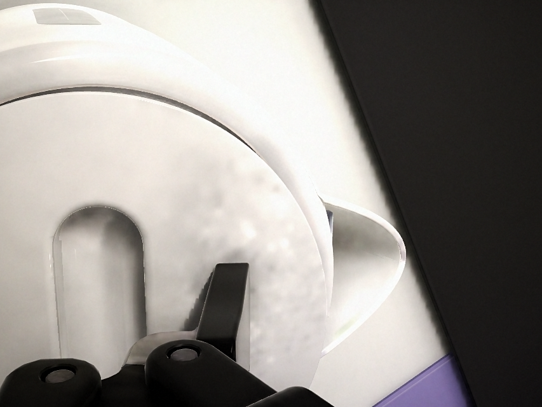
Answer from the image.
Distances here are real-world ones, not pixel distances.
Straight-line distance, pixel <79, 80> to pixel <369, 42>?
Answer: approx. 20.6 centimetres
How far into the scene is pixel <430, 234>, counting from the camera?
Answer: approx. 37.2 centimetres
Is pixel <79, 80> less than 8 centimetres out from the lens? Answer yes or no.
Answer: no
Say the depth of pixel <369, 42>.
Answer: approx. 33.1 centimetres
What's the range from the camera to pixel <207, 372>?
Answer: approx. 10.7 centimetres
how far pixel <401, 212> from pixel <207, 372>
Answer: approx. 26.8 centimetres
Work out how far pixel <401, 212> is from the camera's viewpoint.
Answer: approx. 36.2 centimetres
